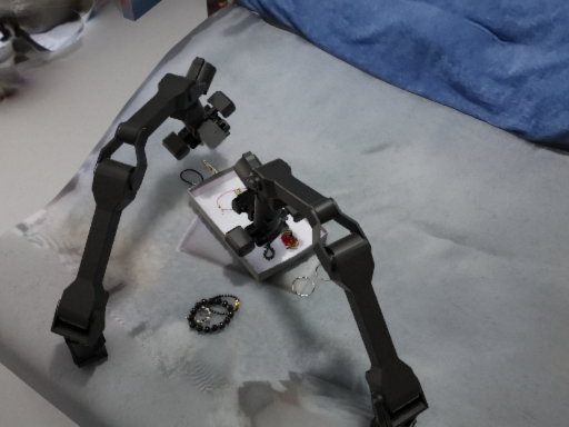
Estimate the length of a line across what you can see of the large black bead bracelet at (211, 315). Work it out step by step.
True size ~ 9.4 cm
Edge pixels: (188, 315), (233, 315)
Size in the image = 233 - 188 = 45 px
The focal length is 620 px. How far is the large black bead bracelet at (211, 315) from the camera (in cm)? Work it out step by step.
Distance from the camera = focal length * true size / size in the image = 620 * 9.4 / 45 = 129.5 cm
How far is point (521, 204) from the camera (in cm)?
156.2
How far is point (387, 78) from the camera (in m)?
1.883
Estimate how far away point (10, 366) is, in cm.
143.0
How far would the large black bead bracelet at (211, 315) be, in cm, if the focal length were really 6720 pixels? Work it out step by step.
Distance from the camera = focal length * true size / size in the image = 6720 * 9.4 / 45 = 1403.7 cm
